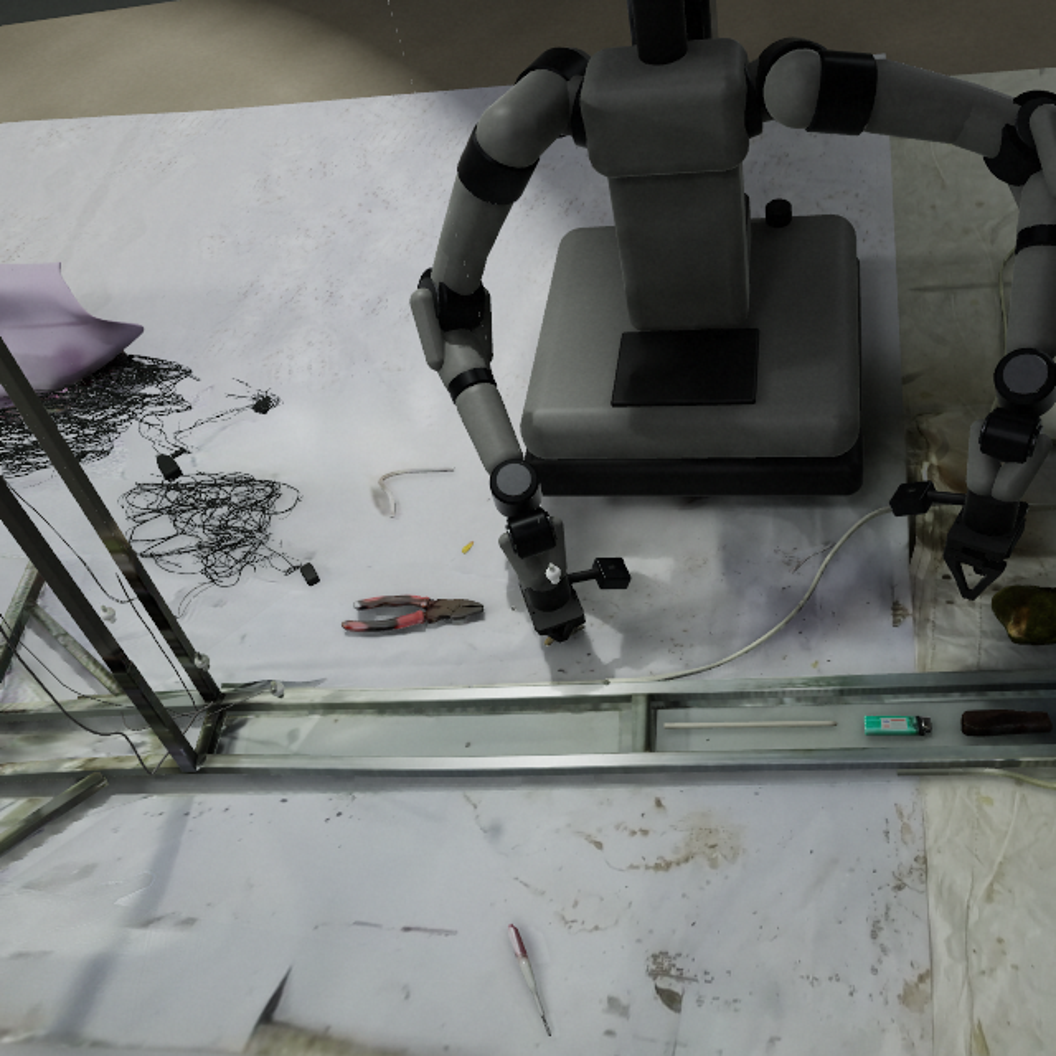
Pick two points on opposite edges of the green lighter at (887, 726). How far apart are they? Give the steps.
Actual span ≈ 7.9 cm
Edge pixels: (864, 726), (930, 726)
Apparent span = 930 − 864 = 66 px
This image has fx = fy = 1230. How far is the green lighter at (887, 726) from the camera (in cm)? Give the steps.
Depth = focal length × actual span / apparent span = 1230 × 7.9 / 66 = 147.2 cm
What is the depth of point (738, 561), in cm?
175.0
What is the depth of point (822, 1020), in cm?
133.6
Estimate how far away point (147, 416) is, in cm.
219.3
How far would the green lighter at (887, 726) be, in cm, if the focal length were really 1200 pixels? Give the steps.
Depth = focal length × actual span / apparent span = 1200 × 7.9 / 66 = 143.6 cm
